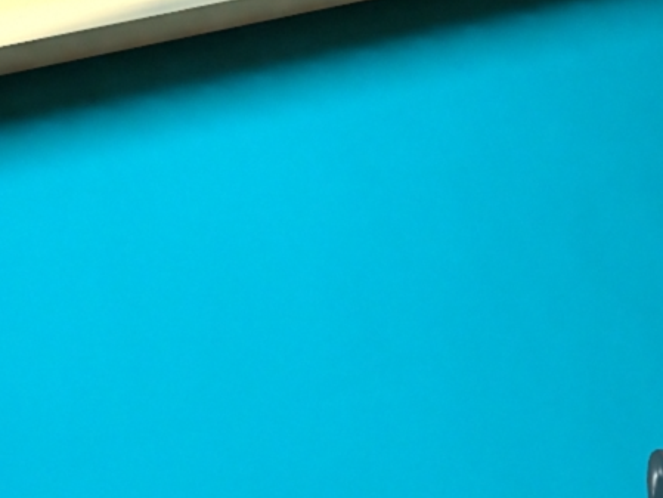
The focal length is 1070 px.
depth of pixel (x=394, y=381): 30.1 cm
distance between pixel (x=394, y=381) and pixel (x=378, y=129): 7.1 cm
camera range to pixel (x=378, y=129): 30.4 cm
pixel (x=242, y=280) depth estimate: 29.4 cm
